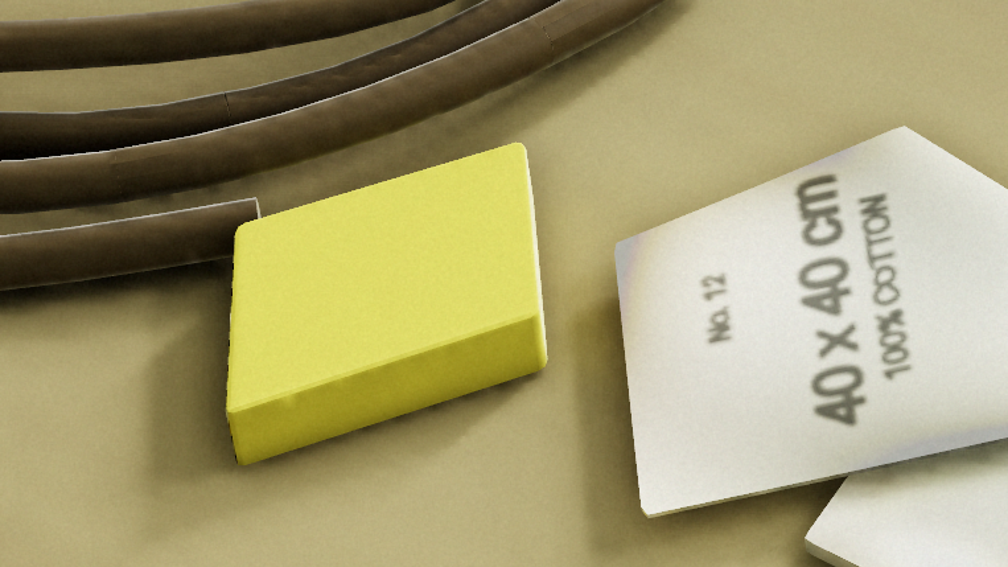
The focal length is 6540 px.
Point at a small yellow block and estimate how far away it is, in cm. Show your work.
Location: (315, 296)
Endpoints: (228, 348), (538, 256)
Apparent size = sqrt((538 - 228)**2 + (348 - 256)**2) = 323 px
Physical size ~ 3.5 cm
Depth = focal length * physical size / apparent size = 6540 * 3.5 / 323 = 70.9 cm
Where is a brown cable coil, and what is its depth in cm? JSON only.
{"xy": [437, 75], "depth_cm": 72.1}
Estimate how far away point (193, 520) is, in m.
0.695
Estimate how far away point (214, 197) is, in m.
0.725
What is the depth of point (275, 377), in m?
0.695
